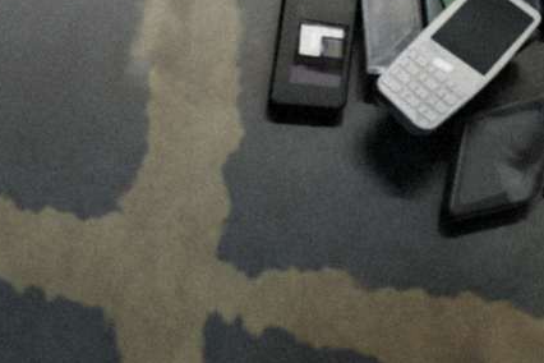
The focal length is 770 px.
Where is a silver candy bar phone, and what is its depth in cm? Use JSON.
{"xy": [466, 38], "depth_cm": 53.2}
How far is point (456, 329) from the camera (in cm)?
53.1
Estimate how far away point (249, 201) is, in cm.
53.8
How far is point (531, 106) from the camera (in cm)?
56.1
